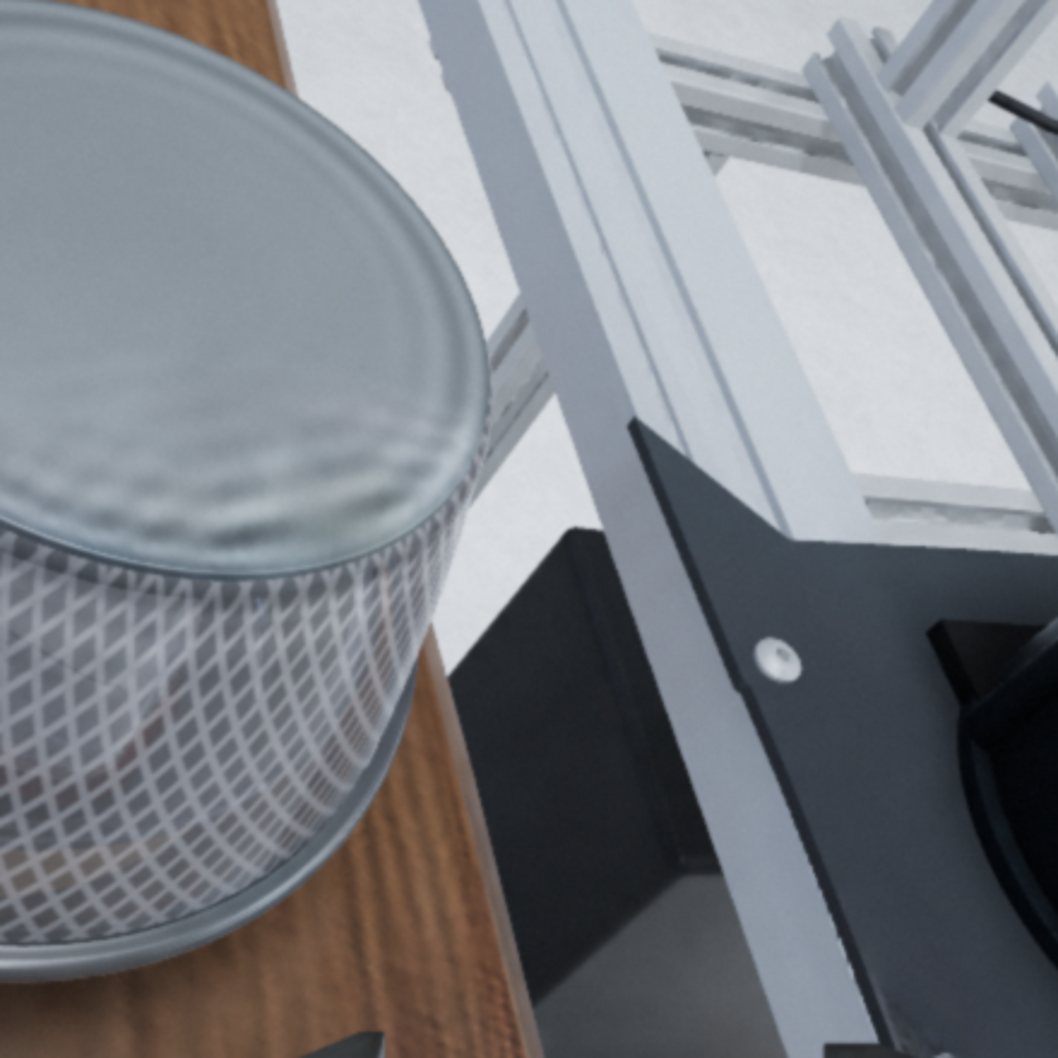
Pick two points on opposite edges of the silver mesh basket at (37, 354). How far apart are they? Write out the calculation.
Physical size ≈ 10.8 cm
Edges: (81, 4), (81, 978)
Size in pixels = 978 − 4 = 974 px
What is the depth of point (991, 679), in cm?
28.9
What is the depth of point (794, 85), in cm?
46.3
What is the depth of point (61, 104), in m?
0.179
